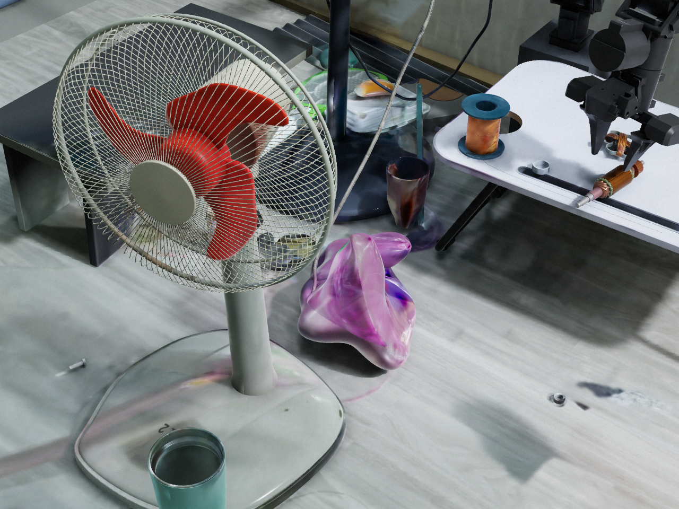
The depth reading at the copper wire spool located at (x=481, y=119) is 1.6 m.
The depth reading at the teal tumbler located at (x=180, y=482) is 1.3 m.
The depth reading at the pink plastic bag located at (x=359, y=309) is 1.5 m.
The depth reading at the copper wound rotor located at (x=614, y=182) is 1.6 m.
